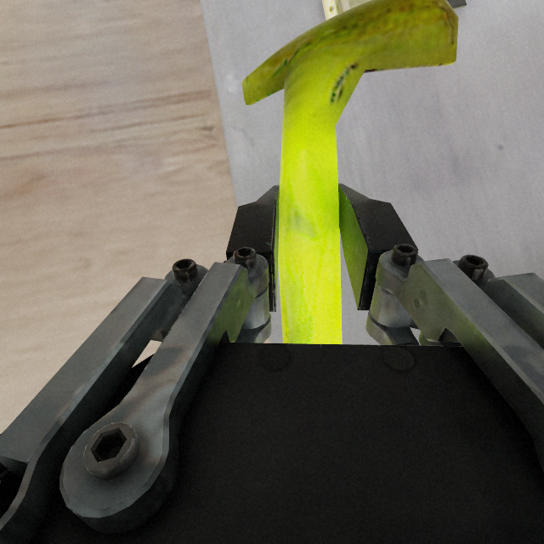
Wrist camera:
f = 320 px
Operator: How much distance lies between the surface at x=123, y=528 and the surface at x=268, y=411, point to point?
Robot: 0.8 inches
Operator: Of the surface at x=123, y=528 and the surface at x=481, y=263, is the latter farther from the camera? (Y/N)
Robot: Y
Operator: Is the distance from the camera to the surface at x=401, y=438 greater than the distance to the surface at x=328, y=224? (Y/N)
Robot: N
Operator: depth of the surface at x=365, y=308
Robot: 3.5 inches
Operator: How far is the surface at x=365, y=308 from the surface at x=481, y=263?
Robot: 1.2 inches
